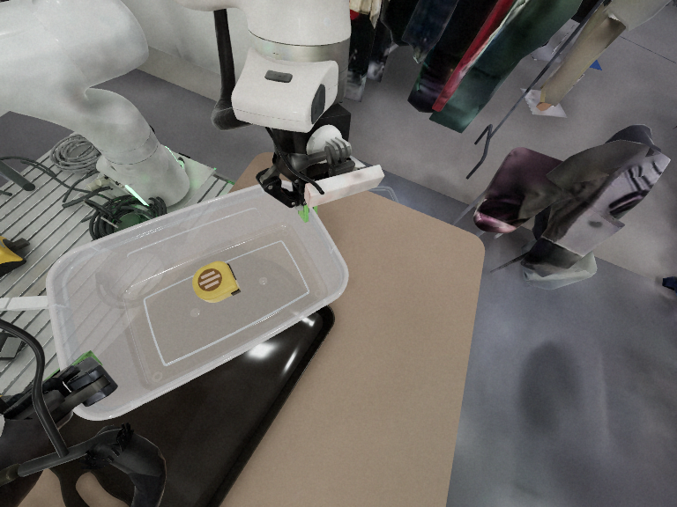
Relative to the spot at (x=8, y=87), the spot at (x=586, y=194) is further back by 25.3 in.
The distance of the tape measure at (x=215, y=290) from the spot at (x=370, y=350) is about 11.6 in.
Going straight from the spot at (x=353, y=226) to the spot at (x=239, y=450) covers 17.9 in.
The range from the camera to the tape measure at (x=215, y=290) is 15.1 in.
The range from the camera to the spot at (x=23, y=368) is 20.0 in.
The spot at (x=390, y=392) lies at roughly 18.0 in from the camera.
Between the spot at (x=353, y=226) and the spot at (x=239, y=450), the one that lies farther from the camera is the spot at (x=353, y=226).
